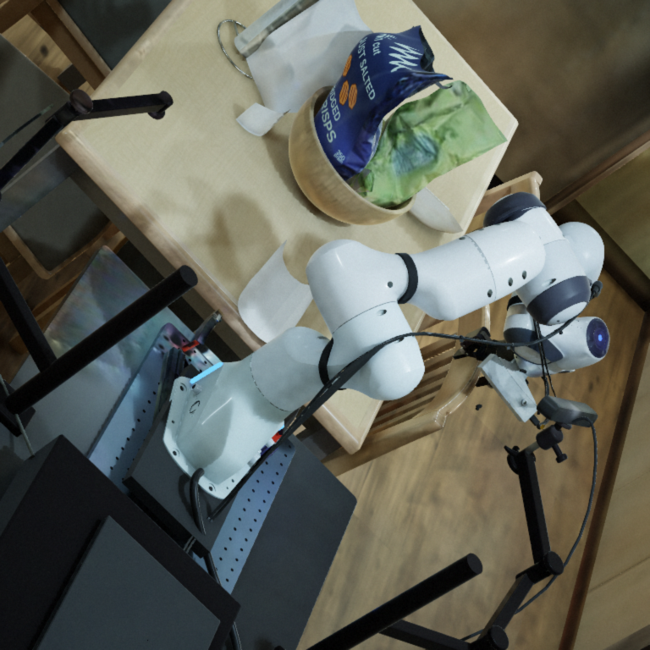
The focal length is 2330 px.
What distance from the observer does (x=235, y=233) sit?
410.2 centimetres

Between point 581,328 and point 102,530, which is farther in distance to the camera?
point 581,328

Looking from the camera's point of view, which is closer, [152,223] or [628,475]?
[152,223]

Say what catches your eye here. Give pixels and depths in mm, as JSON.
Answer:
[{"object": "dark blue chips bag", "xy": [363, 97], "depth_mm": 4130}, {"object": "wooden bowl", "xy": [313, 156], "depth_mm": 4208}, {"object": "white serviette", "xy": [272, 289], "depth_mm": 4094}]

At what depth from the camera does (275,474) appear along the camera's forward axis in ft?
12.375

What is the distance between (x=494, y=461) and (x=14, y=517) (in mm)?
2813

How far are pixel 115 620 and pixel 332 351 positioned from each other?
54.9 centimetres

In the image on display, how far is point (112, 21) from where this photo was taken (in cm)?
476.4

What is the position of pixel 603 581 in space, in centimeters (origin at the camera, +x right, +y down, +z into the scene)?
(67.3, 62.0, 562.2)

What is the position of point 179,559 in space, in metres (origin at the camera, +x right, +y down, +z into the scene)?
(-0.210, 0.339, 3.375)

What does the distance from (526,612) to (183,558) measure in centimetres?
236.4

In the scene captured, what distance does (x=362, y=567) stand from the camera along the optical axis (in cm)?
522.9

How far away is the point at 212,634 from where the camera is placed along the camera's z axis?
331.5 cm

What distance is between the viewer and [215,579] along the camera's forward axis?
349.9 cm

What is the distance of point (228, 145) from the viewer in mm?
4227

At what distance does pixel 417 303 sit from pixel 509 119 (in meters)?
1.656

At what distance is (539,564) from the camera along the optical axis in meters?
3.735

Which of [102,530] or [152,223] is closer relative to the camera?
[102,530]
